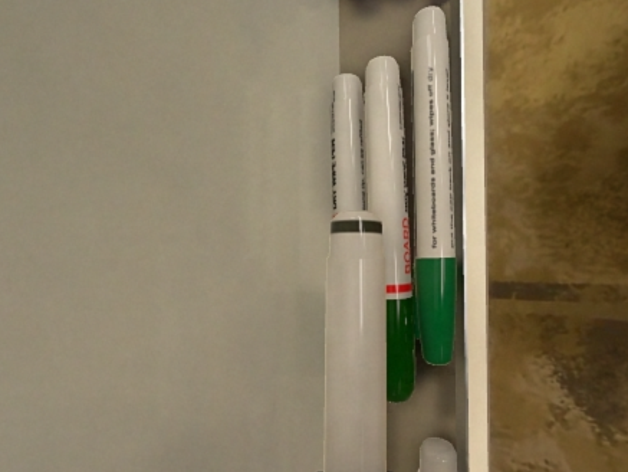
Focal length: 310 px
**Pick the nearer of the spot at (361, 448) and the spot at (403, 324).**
The spot at (361, 448).

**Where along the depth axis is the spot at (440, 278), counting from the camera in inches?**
4 in.

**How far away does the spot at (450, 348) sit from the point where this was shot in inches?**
4 in.

